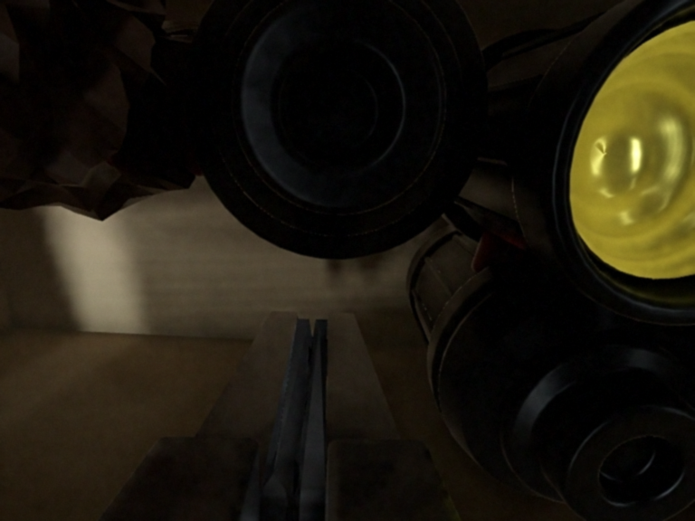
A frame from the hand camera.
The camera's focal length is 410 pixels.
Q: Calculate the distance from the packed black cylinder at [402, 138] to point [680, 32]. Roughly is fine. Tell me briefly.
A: distance from the packed black cylinder at [402, 138] to point [680, 32] is roughly 3 centimeters
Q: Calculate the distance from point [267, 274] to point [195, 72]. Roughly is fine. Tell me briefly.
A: distance from point [267, 274] to point [195, 72] is roughly 7 centimeters
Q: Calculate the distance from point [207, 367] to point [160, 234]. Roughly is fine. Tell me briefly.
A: distance from point [207, 367] to point [160, 234] is roughly 4 centimeters
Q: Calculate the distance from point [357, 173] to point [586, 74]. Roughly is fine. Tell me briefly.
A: distance from point [357, 173] to point [586, 74] is roughly 2 centimeters
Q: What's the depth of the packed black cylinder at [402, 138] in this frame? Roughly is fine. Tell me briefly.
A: The camera sees the packed black cylinder at [402, 138] at a depth of 4 centimeters.
